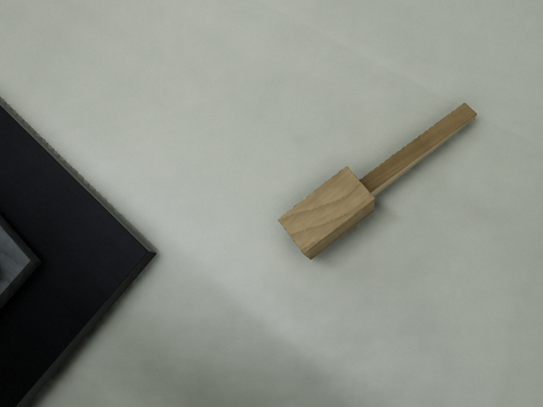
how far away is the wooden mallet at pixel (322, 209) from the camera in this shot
134 millimeters.
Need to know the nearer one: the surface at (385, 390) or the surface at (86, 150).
The surface at (385, 390).
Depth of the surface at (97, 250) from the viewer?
159 millimeters.
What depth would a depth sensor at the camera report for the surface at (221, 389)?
146 millimeters.
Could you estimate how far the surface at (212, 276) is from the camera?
155 millimeters.
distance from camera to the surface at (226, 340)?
149 millimeters.
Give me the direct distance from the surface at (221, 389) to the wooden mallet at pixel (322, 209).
70 millimeters.
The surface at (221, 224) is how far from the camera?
159 millimeters.
